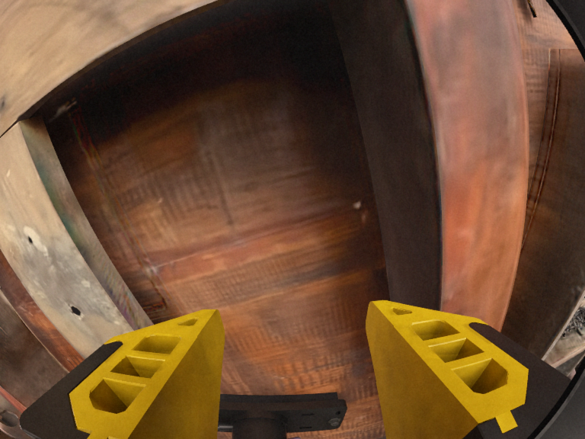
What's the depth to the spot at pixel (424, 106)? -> roughly 3 inches
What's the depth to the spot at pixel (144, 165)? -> roughly 7 inches
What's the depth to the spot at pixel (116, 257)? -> roughly 8 inches
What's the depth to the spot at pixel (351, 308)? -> roughly 9 inches
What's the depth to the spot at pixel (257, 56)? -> roughly 6 inches
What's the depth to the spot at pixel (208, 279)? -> roughly 8 inches
